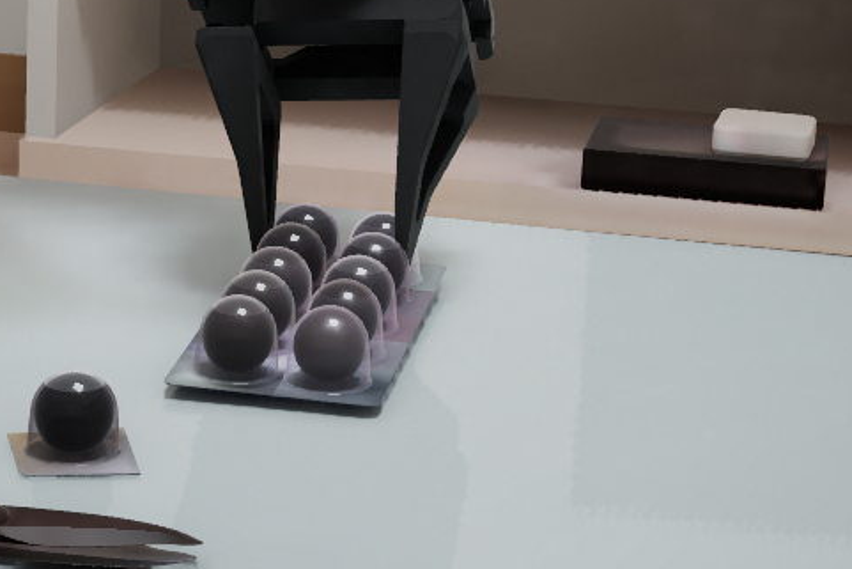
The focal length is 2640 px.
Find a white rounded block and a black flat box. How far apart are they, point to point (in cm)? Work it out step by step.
White rounded block: pixel (782, 146), depth ≈ 243.4 cm
Black flat box: pixel (604, 165), depth ≈ 245.2 cm
Offset in the image plane ≈ 16.2 cm
Depth offset = 245.2 - 243.4 = 1.8 cm
Total distance = √(offset in the image plane² + depth offset²) = √(16.2² + 1.8²) = 16.3 cm
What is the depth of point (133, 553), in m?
0.656
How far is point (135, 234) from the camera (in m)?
0.975
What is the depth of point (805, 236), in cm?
242.7
